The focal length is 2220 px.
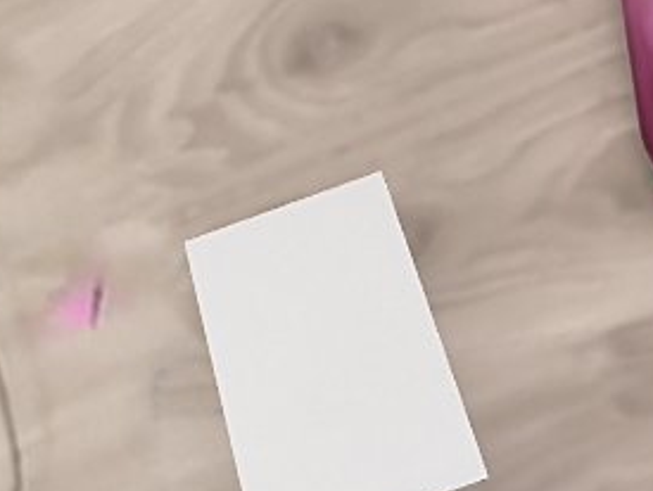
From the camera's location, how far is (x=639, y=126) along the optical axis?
0.937 m

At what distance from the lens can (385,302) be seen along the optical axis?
952mm

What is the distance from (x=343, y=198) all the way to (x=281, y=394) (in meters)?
0.089

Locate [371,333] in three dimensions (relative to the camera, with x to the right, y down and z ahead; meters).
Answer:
(0.019, 0.038, 0.950)

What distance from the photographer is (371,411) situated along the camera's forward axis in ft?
3.098

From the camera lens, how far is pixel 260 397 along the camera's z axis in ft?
3.133

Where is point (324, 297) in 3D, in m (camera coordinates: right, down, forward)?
(-0.001, 0.023, 0.957)

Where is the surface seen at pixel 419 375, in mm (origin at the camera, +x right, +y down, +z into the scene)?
(39, 55, 943)

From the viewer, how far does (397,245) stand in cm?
95.5

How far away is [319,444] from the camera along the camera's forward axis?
3.104 ft

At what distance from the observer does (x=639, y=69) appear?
93.4cm

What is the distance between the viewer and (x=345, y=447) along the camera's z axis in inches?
37.16

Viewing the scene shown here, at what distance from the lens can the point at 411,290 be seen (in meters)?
0.950
